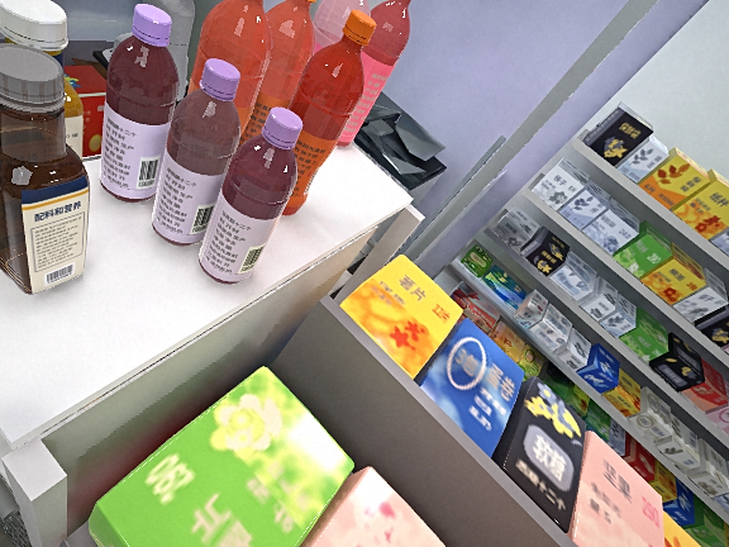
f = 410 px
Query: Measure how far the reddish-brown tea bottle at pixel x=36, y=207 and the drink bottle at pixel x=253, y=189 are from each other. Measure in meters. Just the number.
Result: 0.163
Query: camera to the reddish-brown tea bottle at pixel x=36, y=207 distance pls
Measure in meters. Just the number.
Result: 0.271
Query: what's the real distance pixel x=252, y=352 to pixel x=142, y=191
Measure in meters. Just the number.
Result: 0.343
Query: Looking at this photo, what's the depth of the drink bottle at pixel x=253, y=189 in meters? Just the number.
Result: 0.357
